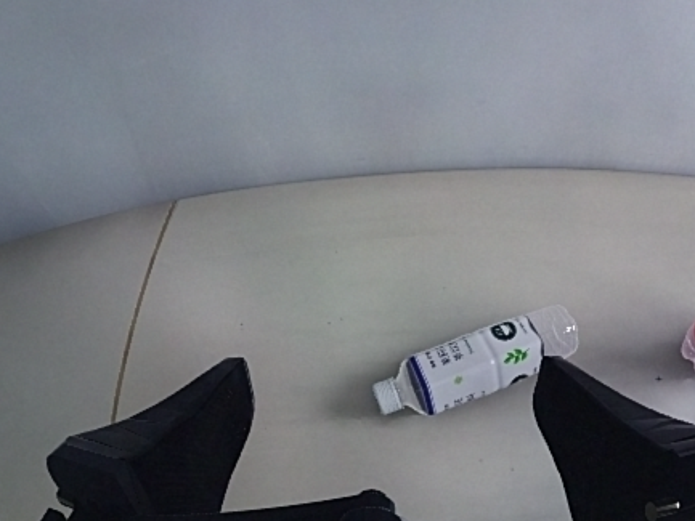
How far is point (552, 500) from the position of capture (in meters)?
0.282

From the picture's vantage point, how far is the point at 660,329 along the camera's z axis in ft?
1.219

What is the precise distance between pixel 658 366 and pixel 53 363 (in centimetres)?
81.6

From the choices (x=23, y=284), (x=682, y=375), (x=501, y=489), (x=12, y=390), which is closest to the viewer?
(x=501, y=489)

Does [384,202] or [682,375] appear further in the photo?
[384,202]

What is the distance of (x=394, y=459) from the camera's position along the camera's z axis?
13.36 inches

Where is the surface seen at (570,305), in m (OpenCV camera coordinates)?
(0.265, 0.050, 0.417)

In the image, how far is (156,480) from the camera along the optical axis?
67 millimetres

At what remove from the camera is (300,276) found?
503 millimetres

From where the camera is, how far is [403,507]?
0.307m

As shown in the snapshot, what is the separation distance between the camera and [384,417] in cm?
36.9

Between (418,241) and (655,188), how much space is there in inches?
17.72

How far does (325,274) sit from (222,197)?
0.262 meters

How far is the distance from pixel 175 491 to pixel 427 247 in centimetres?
46.0

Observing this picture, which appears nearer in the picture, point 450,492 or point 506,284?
point 450,492

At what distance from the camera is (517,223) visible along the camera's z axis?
0.514 meters

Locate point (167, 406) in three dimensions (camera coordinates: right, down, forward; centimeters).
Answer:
(-4.7, 3.5, 9.0)
